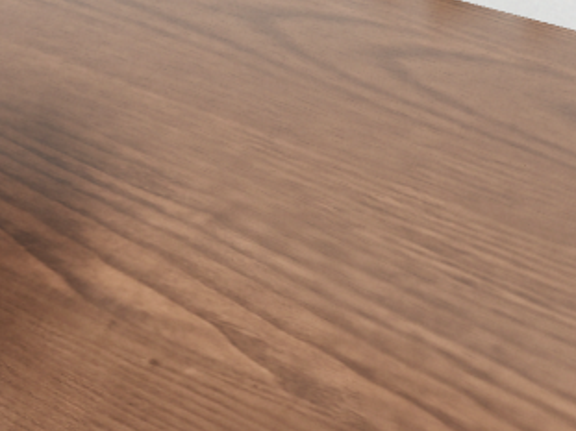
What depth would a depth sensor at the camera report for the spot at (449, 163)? 41 cm
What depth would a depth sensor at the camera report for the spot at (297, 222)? 37 cm
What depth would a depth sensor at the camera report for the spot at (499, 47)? 52 cm
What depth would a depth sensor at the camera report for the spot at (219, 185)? 38 cm
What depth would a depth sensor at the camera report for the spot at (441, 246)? 36 cm
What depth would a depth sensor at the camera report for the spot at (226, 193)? 38 cm
